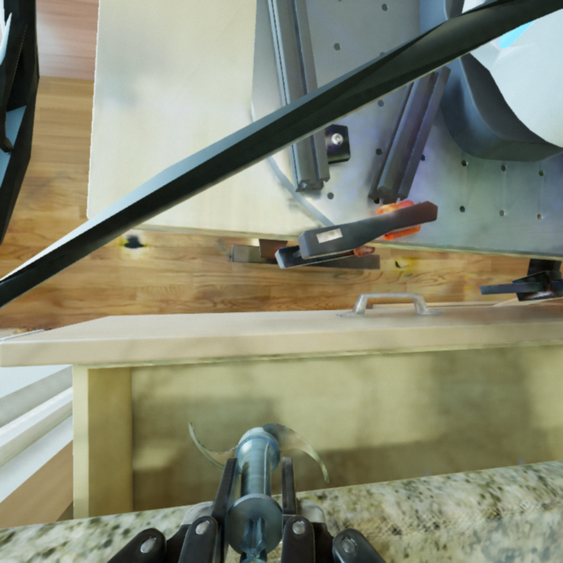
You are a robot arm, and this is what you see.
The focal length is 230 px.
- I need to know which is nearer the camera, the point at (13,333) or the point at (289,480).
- the point at (289,480)
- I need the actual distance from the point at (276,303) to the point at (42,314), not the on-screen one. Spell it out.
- nine hundred sixty-four millimetres
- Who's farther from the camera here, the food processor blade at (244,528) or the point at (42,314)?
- the point at (42,314)
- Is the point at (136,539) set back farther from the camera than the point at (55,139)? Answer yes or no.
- no
